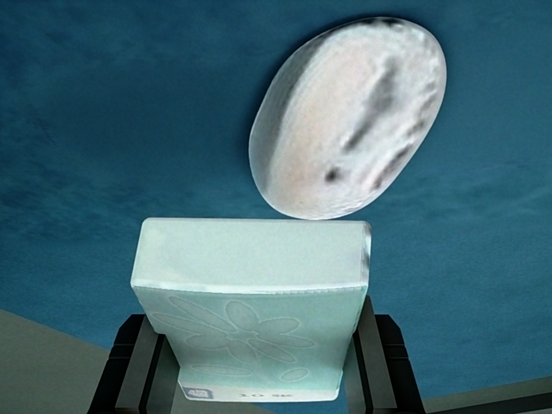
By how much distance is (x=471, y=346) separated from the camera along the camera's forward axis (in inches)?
16.08

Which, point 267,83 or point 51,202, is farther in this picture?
point 51,202

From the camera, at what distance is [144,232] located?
0.352 ft

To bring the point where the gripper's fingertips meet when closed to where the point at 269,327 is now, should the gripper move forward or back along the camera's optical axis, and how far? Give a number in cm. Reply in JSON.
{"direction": "back", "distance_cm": 2.3}

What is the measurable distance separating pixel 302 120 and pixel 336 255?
3.07 inches

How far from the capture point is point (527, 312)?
357mm

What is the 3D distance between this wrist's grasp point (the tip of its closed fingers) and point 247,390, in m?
0.029

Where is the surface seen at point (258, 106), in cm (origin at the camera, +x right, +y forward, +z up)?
(-0.7, 19.4, 4.1)

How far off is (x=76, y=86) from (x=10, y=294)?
0.642ft

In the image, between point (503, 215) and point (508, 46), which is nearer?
point (508, 46)

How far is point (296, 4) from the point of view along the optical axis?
0.160m

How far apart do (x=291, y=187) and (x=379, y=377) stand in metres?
0.094

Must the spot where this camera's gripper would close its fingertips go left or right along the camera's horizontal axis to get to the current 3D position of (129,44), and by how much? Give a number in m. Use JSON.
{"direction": "left", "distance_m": 0.048}

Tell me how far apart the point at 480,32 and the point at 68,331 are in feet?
1.125

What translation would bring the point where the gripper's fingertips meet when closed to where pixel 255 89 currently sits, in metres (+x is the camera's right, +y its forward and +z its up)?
(-0.004, 0.054, 0.080)

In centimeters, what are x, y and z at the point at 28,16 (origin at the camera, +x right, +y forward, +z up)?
(-8.3, 16.1, 6.4)

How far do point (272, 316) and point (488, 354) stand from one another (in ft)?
1.269

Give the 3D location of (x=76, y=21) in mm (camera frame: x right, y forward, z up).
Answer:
(-68, 163, 63)

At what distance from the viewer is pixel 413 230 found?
0.268m

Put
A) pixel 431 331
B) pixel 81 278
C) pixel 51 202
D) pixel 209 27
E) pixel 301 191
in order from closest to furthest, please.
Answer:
pixel 209 27, pixel 301 191, pixel 51 202, pixel 81 278, pixel 431 331

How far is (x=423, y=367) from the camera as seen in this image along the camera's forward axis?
0.450 m

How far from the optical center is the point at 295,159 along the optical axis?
17.8 centimetres

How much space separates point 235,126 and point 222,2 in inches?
2.17

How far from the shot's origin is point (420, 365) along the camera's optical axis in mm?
444

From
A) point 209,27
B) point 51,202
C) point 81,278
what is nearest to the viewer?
point 209,27

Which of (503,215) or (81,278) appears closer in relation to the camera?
(503,215)

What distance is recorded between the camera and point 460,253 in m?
0.288
